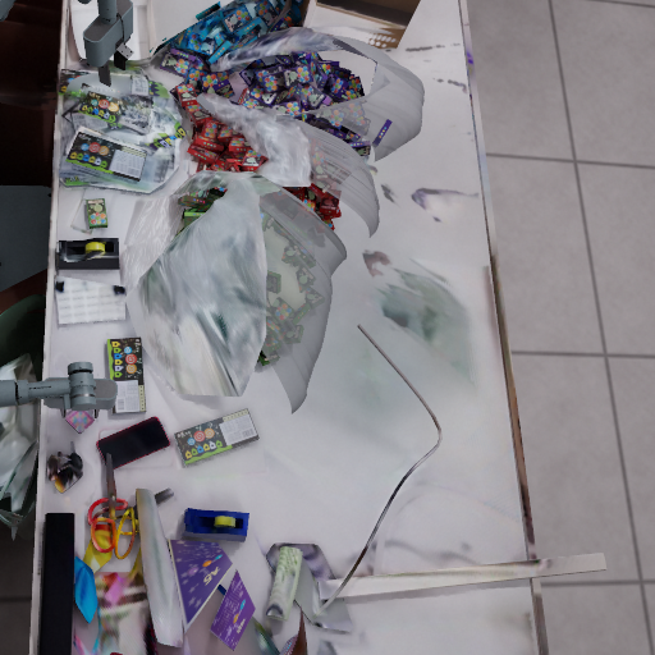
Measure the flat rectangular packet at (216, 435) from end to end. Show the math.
True size ≈ 19.0 cm
Endpoints: (179, 449), (253, 423)
Size in pixels = sqrt((253 - 179)^2 + (449 - 423)^2) = 78 px
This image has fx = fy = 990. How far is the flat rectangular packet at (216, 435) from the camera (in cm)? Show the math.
Depth = focal length * true size / size in pixels = 990 * 19.0 / 78 = 241.2 cm
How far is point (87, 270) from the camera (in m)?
2.472
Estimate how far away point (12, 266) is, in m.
2.825
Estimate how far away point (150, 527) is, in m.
2.242
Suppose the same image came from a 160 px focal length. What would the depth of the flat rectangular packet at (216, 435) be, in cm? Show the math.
Depth = focal length * true size / size in pixels = 160 * 19.0 / 78 = 39.0 cm
